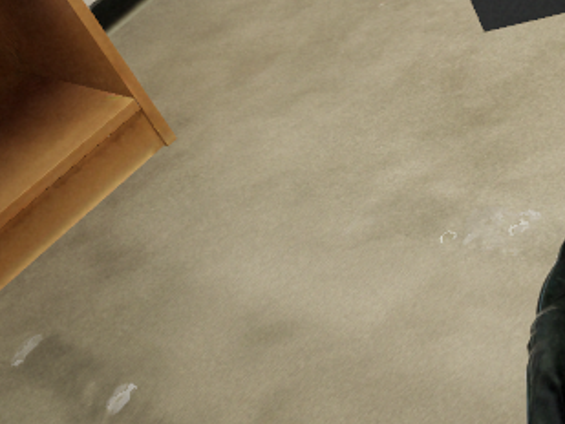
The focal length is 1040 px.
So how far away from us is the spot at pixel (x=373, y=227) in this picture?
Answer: Looks like 36.9 inches.
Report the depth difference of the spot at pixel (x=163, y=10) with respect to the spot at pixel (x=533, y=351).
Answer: Estimated 47.3 inches.
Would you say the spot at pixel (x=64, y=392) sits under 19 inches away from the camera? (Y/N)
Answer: N
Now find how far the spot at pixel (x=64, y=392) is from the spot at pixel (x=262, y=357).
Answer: 8.3 inches or so.
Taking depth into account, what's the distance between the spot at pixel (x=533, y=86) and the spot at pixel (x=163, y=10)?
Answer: 29.1 inches
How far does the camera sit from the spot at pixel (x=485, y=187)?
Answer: I'd estimate 35.5 inches.
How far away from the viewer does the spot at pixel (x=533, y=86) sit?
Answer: It's 38.6 inches away.
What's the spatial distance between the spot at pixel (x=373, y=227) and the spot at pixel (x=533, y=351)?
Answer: Looks like 22.4 inches.
